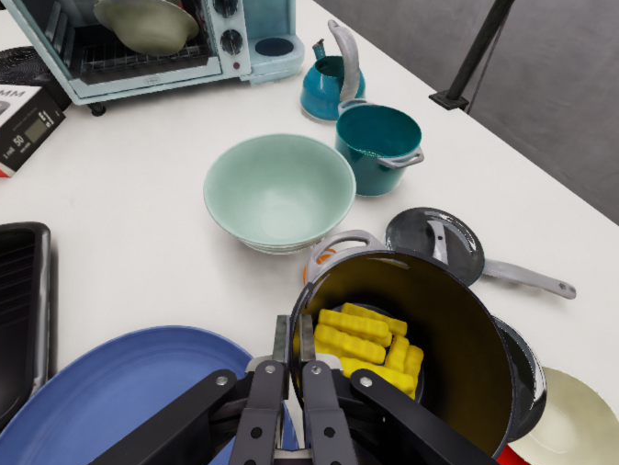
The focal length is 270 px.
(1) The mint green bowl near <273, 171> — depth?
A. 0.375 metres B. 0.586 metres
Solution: A
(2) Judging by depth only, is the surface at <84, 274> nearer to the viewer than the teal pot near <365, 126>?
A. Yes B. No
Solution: A
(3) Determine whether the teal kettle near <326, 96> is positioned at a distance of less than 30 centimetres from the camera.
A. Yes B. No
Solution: B
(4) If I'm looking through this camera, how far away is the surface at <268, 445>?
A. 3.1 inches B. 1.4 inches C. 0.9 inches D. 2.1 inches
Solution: A
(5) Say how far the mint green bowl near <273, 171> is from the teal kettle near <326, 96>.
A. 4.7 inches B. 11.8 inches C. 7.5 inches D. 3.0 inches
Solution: C
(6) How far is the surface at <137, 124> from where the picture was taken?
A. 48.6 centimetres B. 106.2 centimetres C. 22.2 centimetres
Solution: A
